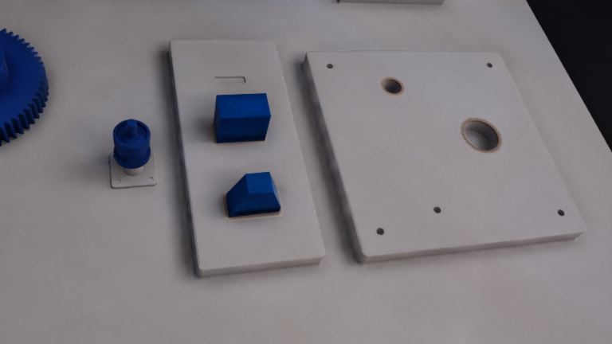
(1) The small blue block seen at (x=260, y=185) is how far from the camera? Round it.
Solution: 8 inches.
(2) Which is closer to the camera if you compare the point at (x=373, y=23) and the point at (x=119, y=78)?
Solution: The point at (x=119, y=78).
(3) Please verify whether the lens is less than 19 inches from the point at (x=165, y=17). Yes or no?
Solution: Yes.
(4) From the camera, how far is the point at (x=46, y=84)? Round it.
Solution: 9 inches.
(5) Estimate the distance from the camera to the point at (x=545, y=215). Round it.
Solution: 10 inches.
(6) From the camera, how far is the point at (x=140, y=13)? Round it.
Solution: 11 inches.
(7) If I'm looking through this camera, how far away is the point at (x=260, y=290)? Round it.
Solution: 9 inches.
